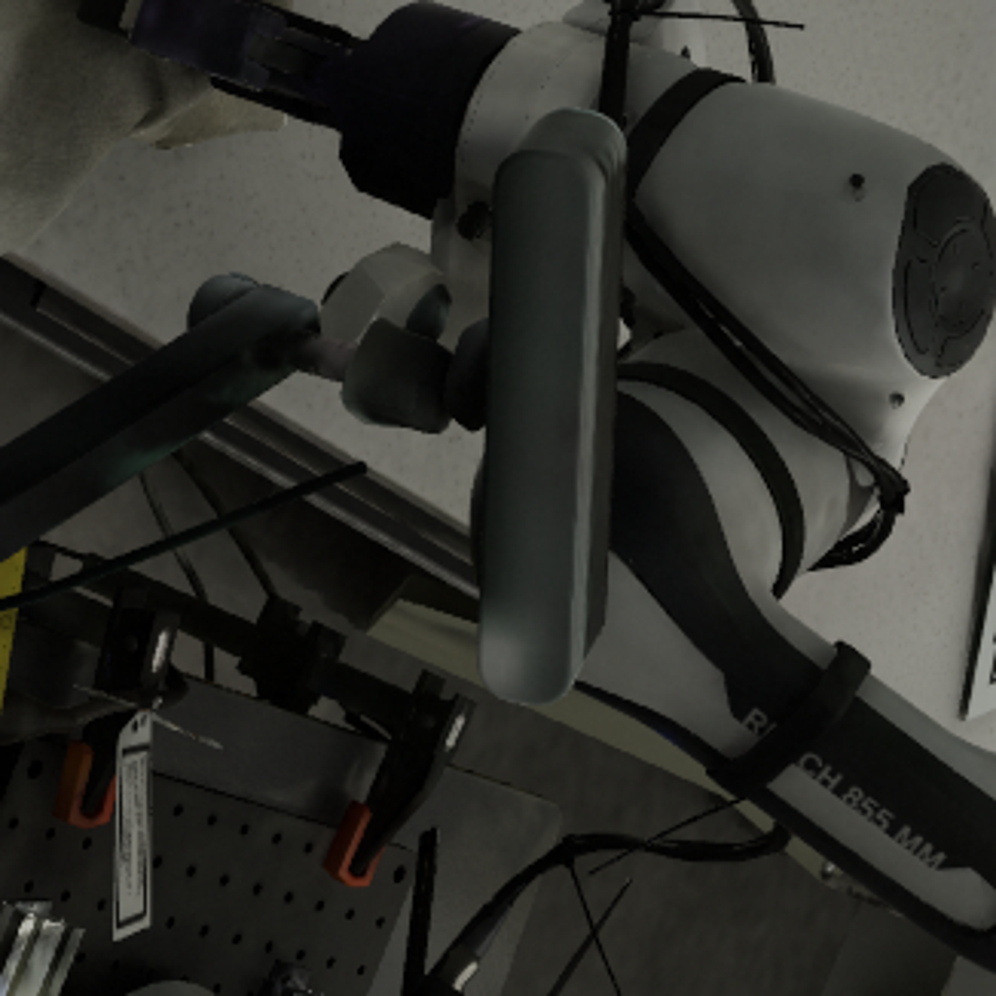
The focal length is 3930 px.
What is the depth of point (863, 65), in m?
1.931
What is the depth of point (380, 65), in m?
1.379
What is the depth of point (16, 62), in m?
1.442
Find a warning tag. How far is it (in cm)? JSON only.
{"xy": [139, 768], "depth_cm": 168.5}
